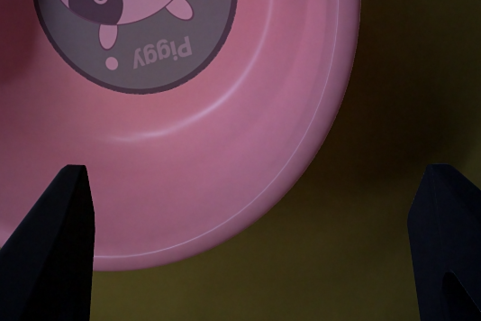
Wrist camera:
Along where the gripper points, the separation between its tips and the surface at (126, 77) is 30 centimetres.
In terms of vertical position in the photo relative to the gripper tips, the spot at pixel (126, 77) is further up.
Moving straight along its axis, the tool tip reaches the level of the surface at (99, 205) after 20 centimetres.
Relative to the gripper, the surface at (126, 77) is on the left.
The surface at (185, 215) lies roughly 30 centimetres from the fingertips.
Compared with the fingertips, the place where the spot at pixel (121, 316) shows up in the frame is lower.
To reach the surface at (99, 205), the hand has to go left.
